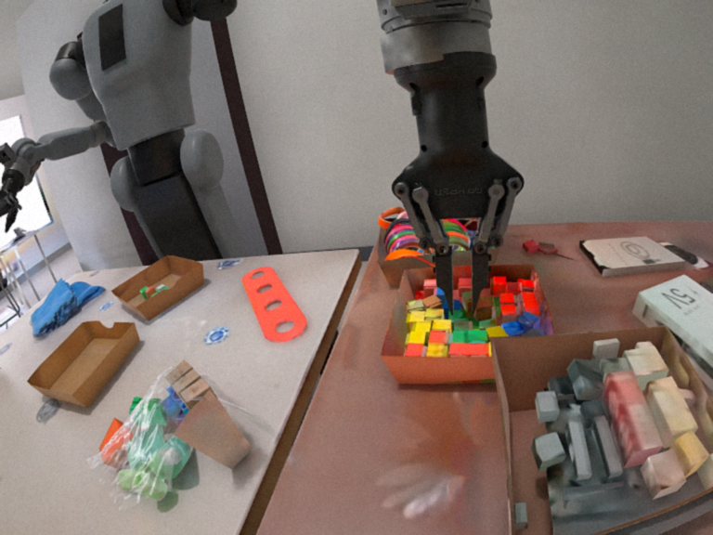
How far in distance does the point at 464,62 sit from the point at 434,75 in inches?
0.79

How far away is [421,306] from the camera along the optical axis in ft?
1.00

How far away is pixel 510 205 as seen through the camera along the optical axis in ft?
0.70

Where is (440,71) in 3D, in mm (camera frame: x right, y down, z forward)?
(49, -114, 174)

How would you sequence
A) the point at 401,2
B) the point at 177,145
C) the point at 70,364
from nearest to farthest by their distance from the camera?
the point at 401,2, the point at 70,364, the point at 177,145

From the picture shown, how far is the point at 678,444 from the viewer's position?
9.9 cm

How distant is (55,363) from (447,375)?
1.636ft

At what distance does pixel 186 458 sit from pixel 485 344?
0.810 ft

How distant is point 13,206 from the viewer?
49.1cm

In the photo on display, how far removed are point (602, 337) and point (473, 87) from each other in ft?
0.58

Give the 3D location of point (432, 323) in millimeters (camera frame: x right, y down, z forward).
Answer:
(64, 48, 288)

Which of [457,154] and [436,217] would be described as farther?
[436,217]

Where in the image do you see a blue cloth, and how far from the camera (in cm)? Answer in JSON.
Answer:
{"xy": [77, 299], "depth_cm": 52.5}

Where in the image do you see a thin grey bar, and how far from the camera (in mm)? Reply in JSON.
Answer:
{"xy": [602, 444], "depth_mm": 127}

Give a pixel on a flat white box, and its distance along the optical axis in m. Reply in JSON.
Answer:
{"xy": [647, 256], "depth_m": 0.325}

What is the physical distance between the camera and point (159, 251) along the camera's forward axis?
796 mm

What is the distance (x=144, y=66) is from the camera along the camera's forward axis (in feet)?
1.74

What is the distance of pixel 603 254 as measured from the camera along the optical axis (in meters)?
0.35

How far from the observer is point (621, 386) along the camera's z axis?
5.58 inches

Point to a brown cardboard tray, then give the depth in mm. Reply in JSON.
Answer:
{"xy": [81, 359], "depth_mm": 371}
